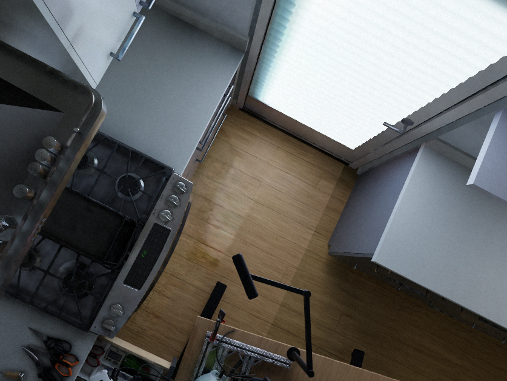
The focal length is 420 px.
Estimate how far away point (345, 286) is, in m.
2.86
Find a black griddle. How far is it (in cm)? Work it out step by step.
Position in the image: (115, 239)
Opposite edges: (79, 252), (104, 205)
Apparent size = sqrt((104 - 79)^2 + (252 - 205)^2) = 53 px
True size: about 22.3 cm
Distance from the camera = focal length * true size / apparent size = 420 * 22.3 / 53 = 176.7 cm
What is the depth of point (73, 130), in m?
1.05
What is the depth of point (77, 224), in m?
1.78
